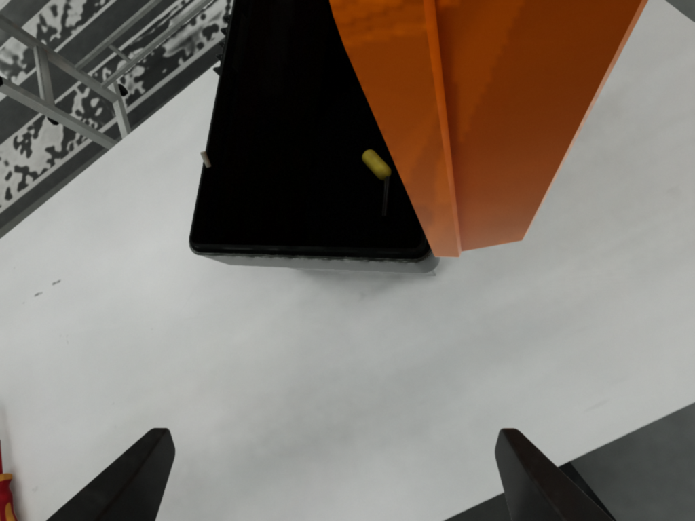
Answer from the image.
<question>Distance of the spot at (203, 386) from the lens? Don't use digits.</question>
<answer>four hundred ten millimetres</answer>
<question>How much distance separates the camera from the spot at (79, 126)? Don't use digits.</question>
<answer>one thousand three hundred ten millimetres</answer>
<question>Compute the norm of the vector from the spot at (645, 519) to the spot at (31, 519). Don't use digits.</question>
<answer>one thousand one hundred sixty-nine millimetres</answer>
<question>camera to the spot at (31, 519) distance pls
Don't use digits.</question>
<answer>four hundred forty-nine millimetres</answer>
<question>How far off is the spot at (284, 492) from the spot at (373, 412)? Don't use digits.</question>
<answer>one hundred nineteen millimetres</answer>
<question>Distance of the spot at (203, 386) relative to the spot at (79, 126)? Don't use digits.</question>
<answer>one thousand three hundred fifty-eight millimetres</answer>
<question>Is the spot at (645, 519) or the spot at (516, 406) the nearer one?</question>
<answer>the spot at (516, 406)</answer>
